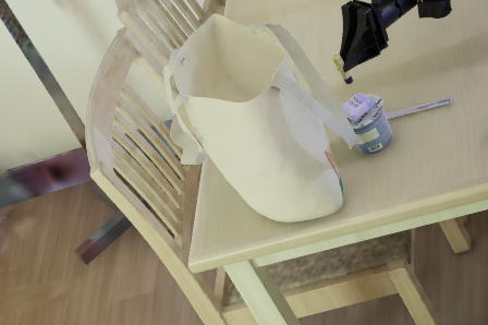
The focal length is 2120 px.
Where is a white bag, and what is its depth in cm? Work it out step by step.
Position in the image: (221, 106)
Endpoints: (192, 33), (317, 217)
Size in the image = √((317 − 192)² + (217 − 33)²) = 222 px
Real size ≈ 42.2 cm
Depth = focal length × real size ÷ size in the image = 2120 × 42.2 ÷ 222 = 403.0 cm
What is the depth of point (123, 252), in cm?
546.9
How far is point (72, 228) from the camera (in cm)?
564.2
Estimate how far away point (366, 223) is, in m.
3.96
